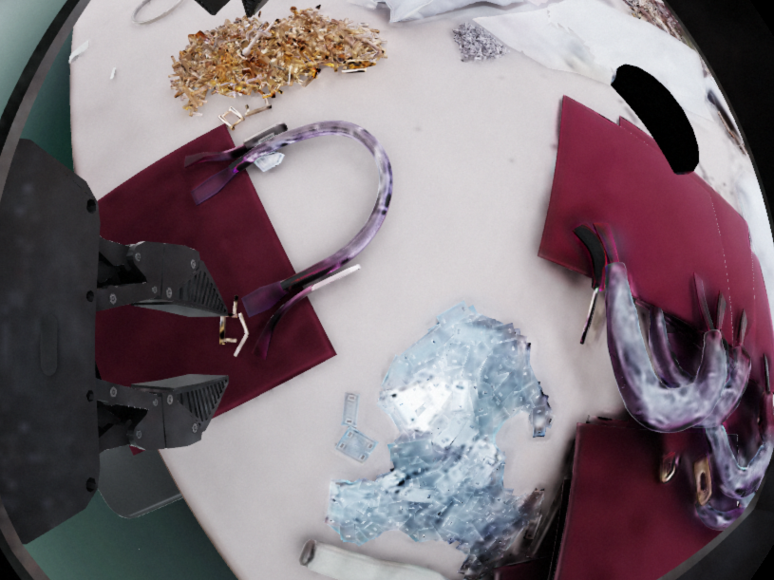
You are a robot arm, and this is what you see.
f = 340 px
Prompt: Is the separation between the spot at column 134, row 96 and the tool tip below 7 inches?
Response: no

Prompt: If the end effector wanted to touch the spot at column 261, row 490, how should it shift along each of its own axes, in inches?
Response: right: 0.8 inches, down: 4.4 inches, forward: 1.7 inches

Prompt: If the end effector travels 3 inches straight along where it's pointed, does it stop short of the spot at column 424, row 18?
Response: no

